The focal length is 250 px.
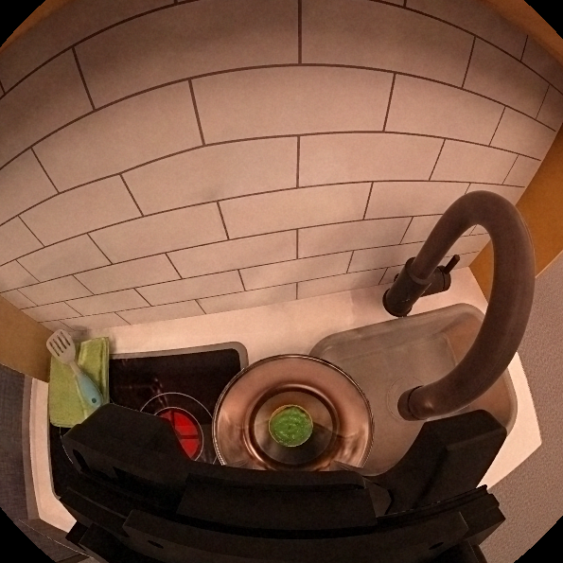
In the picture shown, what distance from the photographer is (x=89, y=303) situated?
20.9 cm

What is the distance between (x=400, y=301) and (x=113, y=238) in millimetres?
260

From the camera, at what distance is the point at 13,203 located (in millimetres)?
95

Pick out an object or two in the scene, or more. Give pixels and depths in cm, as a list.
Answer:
- utensil (70, 352): 21.9 cm

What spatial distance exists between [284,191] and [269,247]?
53 millimetres

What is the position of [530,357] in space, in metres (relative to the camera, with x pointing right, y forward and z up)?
(1.210, 0.759, -0.378)

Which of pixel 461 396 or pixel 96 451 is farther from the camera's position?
pixel 461 396

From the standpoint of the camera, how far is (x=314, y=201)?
158 millimetres

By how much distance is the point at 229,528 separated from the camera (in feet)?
0.075

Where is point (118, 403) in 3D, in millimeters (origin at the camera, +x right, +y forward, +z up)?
(-173, 207, -130)

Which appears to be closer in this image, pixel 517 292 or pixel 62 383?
pixel 517 292

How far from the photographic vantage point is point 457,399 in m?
0.088

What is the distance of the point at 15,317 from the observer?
181mm

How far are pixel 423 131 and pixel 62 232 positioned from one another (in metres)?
0.250

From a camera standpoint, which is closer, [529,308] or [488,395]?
[529,308]

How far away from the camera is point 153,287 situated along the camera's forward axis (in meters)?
0.207

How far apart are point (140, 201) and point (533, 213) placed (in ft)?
1.154

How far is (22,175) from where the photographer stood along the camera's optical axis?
8.4 cm
